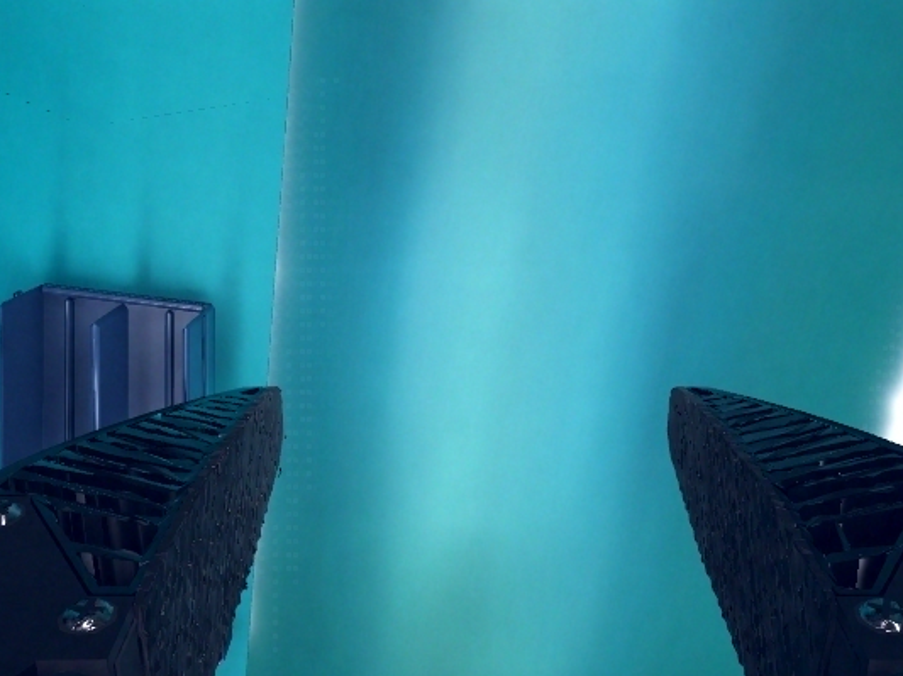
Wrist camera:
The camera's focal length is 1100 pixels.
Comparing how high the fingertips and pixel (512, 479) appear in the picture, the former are higher.
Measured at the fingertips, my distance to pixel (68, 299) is 11.2 cm.
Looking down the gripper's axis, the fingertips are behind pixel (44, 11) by 6.9 cm.
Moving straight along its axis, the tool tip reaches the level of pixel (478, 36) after 6.8 cm.
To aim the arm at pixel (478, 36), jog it 0.1 cm to the right and 5.0 cm up.
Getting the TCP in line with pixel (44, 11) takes 8.8 cm to the left and 5.5 cm up.
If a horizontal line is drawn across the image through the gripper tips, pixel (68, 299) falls above it.
